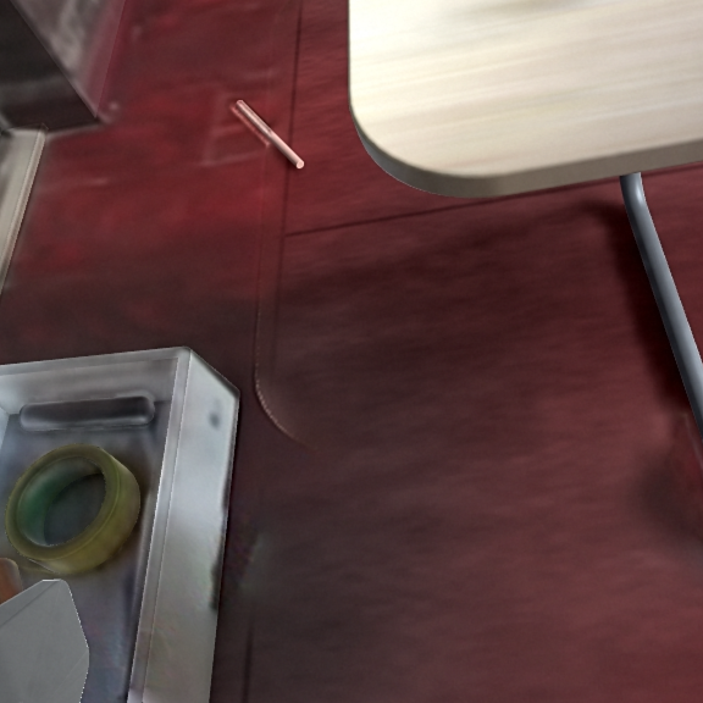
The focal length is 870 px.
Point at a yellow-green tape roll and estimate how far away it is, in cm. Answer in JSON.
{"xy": [51, 477], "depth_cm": 81.7}
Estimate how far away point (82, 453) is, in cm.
80.2
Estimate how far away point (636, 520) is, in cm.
71.5
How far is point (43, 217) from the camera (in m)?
1.06
